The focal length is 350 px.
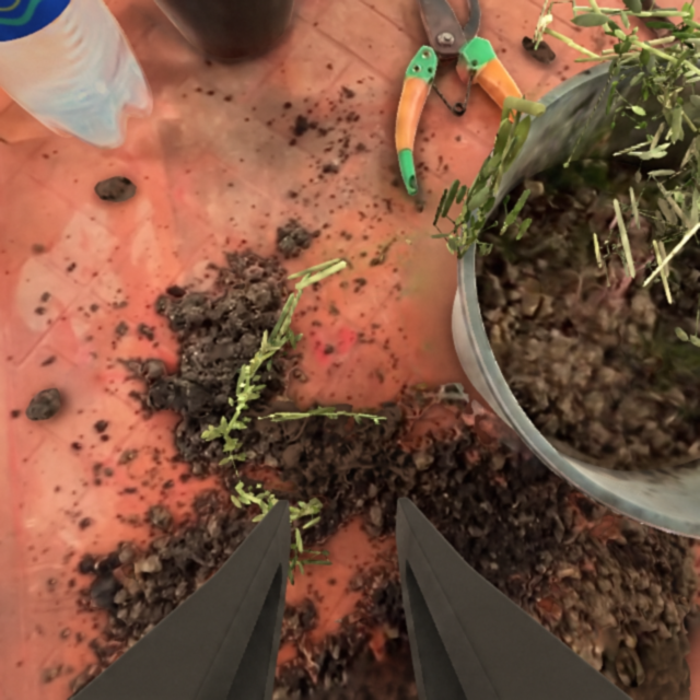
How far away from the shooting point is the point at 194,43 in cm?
27.8

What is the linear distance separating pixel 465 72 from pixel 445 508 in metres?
0.339

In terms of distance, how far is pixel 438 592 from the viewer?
0.061 meters

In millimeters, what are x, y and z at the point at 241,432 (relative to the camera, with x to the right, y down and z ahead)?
(-76, 57, 242)

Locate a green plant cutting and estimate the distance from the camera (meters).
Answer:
[276, 343], 0.233 meters

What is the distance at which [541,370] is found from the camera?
0.193 meters

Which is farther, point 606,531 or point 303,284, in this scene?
point 606,531

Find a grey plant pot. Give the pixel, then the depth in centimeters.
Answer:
(661, 130), 15.6 centimeters

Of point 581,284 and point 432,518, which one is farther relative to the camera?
point 432,518

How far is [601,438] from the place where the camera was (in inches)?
7.56

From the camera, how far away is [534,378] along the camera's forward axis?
19.0 centimetres

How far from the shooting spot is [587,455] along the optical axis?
19.0cm

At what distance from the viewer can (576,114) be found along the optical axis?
17.8 cm

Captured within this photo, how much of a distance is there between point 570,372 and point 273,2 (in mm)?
327

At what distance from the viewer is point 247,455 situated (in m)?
0.241

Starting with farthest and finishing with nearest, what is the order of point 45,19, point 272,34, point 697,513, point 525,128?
point 272,34, point 45,19, point 697,513, point 525,128

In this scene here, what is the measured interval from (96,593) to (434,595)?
0.272m

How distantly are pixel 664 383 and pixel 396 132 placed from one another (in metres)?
0.249

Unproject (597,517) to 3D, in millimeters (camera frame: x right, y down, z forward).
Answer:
(177, 120, 249)
